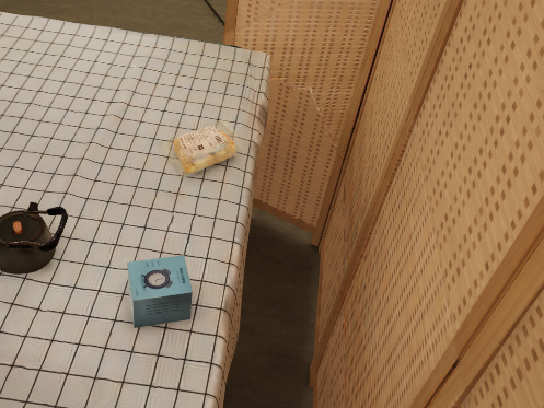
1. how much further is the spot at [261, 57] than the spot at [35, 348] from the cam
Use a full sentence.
How much farther the spot at [261, 57] is than the spot at [35, 348] from the camera: 61.3cm.
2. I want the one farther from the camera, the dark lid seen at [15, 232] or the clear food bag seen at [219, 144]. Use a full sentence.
Between the dark lid seen at [15, 232] and the clear food bag seen at [219, 144], the object deeper in the scene is the clear food bag.
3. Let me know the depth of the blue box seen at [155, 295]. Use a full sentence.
The blue box seen at [155, 295] appears at a camera distance of 83.9cm.
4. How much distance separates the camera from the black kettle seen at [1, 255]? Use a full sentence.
The camera sees the black kettle seen at [1, 255] at a depth of 89.4cm.
